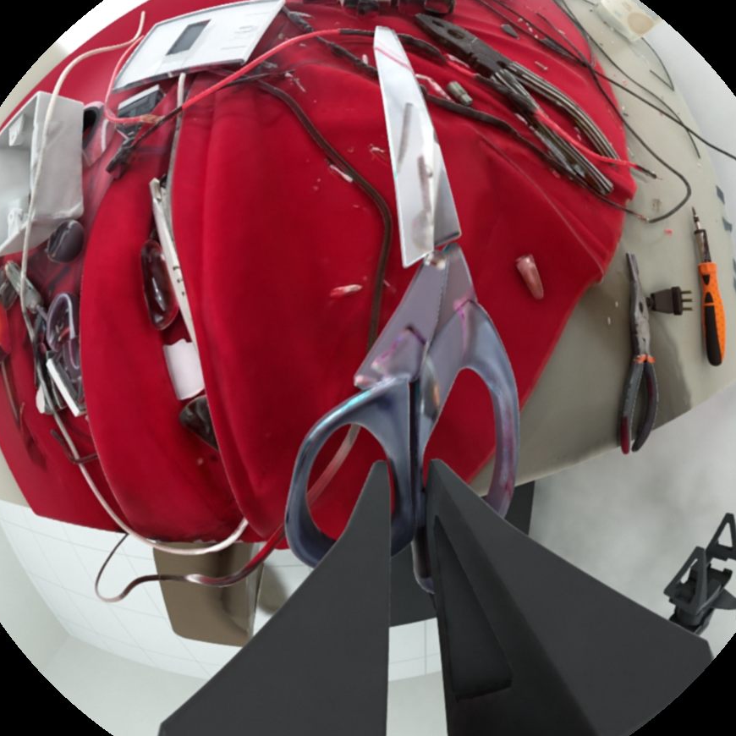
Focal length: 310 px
**Question:** The dark combination pliers seen at (510, 71) to the scissors seen at (435, 335), how far? Tell me briefly.
**Answer:** ~25.6 cm

**Question:** The white cable seen at (64, 431) to the white plastic cover plate seen at (222, 46), how far? Tell me briefly.
**Answer:** ~29.5 cm

**Question:** The orange handled screwdriver seen at (713, 315) to the red wire seen at (423, 45), how far? Tell me briefly.
**Answer:** ~38.4 cm

**Question:** The spot at (379, 33) to the spot at (397, 85), how far? Tell me briefly.
**Answer:** ~3.5 cm

**Question:** The spot at (127, 119) to the spot at (437, 414), how far? Tell me briefly.
**Answer:** ~23.4 cm

**Question:** The spot at (218, 286) to the spot at (557, 404), how far? Tell me briefly.
**Answer:** ~21.5 cm

